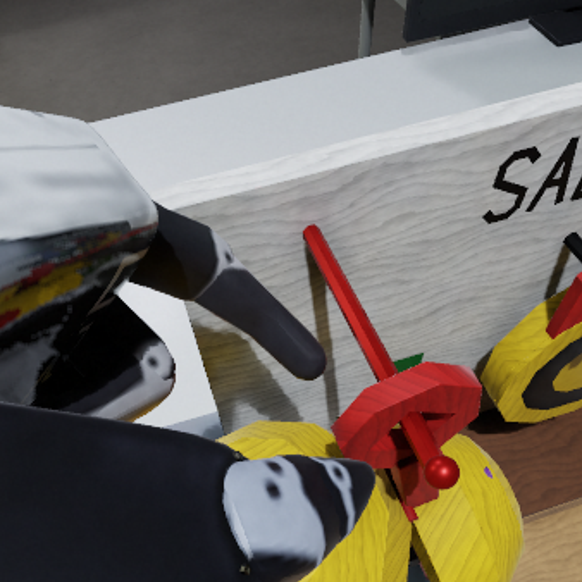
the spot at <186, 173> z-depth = 0.66 m
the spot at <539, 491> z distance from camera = 0.30 m
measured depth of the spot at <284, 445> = 0.17 m
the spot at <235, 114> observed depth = 0.74 m
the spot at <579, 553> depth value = 0.31 m
